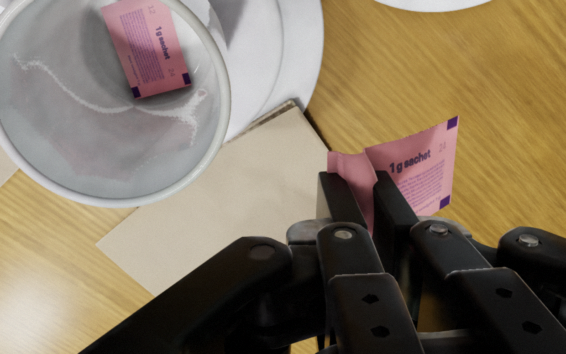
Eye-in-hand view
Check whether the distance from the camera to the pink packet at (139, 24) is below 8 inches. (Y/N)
N
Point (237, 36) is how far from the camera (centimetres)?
32.3 centimetres
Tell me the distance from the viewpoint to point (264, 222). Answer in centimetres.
38.2 centimetres
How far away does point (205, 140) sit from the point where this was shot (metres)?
0.233 metres
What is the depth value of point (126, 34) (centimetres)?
30.9 centimetres
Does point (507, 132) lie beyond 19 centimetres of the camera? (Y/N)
Y
